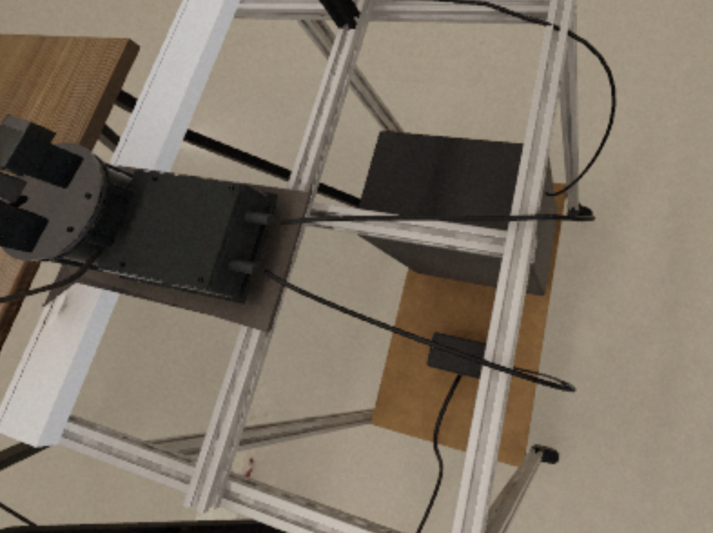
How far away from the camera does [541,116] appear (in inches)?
15.29

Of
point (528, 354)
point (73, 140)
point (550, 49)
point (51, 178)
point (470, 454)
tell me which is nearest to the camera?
point (470, 454)

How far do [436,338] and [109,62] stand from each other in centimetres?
62.6

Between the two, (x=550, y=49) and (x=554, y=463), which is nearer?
(x=550, y=49)

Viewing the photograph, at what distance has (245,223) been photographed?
0.427 metres

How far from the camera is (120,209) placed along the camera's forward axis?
0.458m

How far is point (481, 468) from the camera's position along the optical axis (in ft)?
1.179

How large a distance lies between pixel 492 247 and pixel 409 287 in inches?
22.60

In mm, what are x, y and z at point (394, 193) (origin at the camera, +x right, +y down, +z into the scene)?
(63, -105, 688)

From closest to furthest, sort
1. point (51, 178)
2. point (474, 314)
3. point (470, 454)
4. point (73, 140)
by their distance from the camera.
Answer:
1. point (470, 454)
2. point (51, 178)
3. point (73, 140)
4. point (474, 314)

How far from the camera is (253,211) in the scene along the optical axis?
1.416 ft

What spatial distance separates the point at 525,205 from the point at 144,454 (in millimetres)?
390

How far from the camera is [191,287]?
41.9 cm

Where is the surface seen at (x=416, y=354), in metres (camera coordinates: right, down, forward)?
(0.127, 0.156, 0.939)

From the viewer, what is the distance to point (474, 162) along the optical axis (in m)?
0.647

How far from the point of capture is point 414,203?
67.2cm

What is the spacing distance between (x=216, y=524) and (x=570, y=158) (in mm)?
887

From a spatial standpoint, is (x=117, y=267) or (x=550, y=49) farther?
(x=117, y=267)

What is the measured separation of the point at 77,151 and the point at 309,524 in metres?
0.351

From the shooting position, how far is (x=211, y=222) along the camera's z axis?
41.9cm

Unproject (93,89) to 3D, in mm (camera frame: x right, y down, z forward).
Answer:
(-279, -201, 595)

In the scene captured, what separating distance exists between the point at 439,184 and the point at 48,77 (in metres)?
0.482

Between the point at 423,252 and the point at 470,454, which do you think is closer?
the point at 470,454
